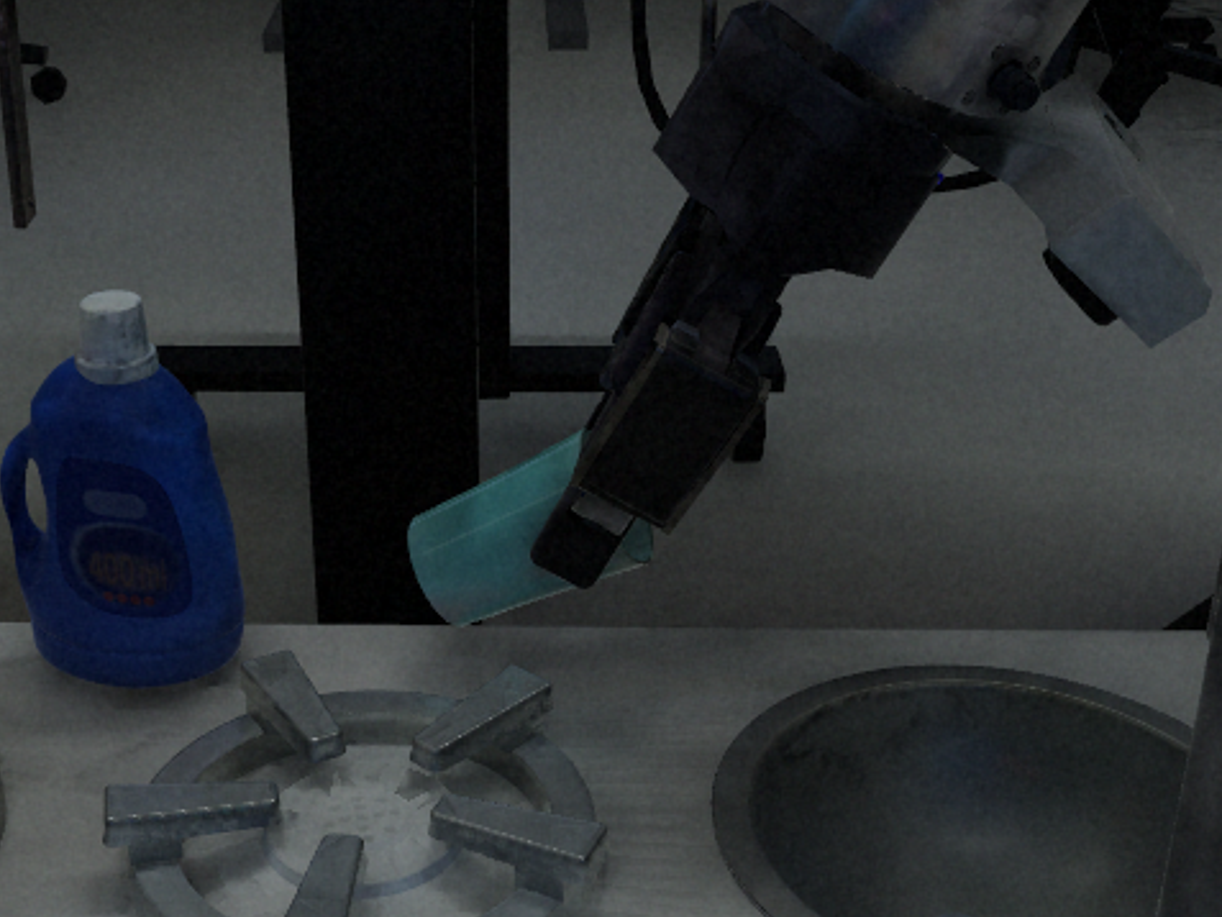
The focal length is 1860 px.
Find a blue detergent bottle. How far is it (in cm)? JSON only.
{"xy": [131, 623], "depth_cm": 59.1}
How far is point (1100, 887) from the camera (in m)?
0.573
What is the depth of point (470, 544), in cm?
58.4
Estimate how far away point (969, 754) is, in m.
0.597
